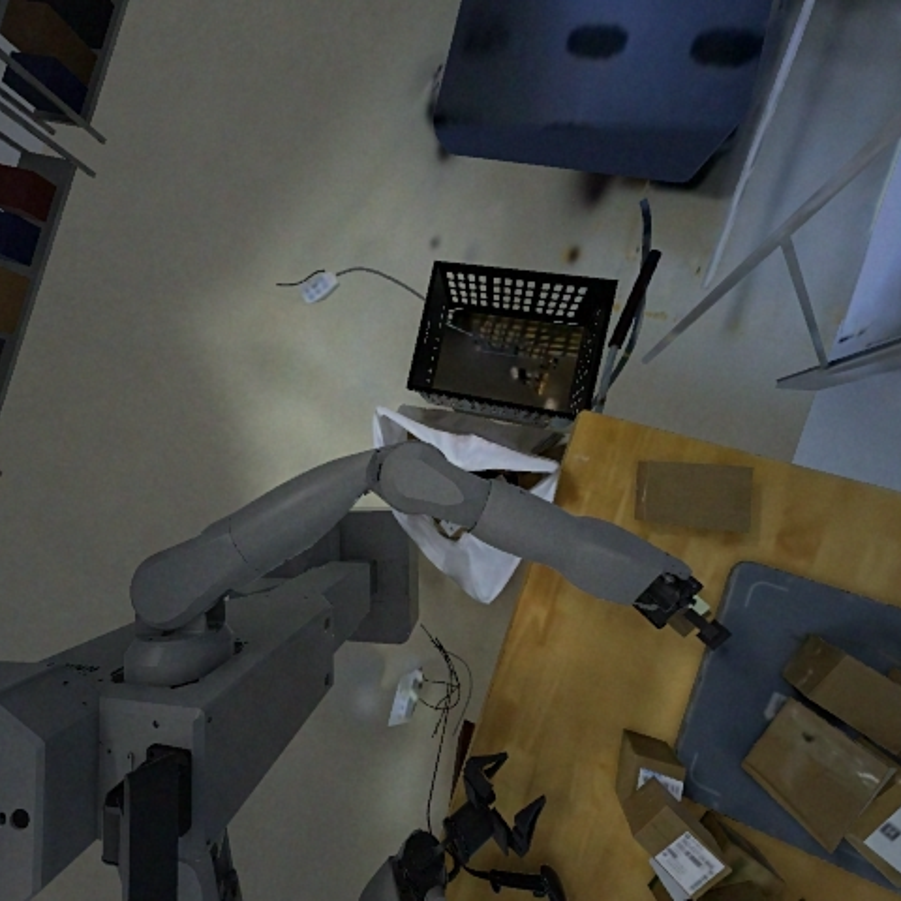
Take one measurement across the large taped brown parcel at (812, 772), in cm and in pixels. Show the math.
True size ~ 16.9 cm
Edge pixels: (785, 808), (844, 732)
Size in the image = sqrt((844 - 785)**2 + (808 - 732)**2) = 96 px
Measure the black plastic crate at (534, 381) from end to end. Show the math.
True size ~ 47.9 cm
Edge pixels: (420, 322), (602, 357)
Size in the image = sqrt((602 - 420)**2 + (357 - 322)**2) = 185 px
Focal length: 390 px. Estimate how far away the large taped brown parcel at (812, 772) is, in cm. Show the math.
Distance from the camera = focal length * true size / size in the image = 390 * 16.9 / 96 = 68.7 cm
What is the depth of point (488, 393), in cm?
131.6
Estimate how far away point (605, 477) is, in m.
0.888
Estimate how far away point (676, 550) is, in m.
0.849
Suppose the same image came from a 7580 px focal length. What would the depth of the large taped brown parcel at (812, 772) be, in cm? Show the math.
Distance from the camera = focal length * true size / size in the image = 7580 * 16.9 / 96 = 1334.4 cm
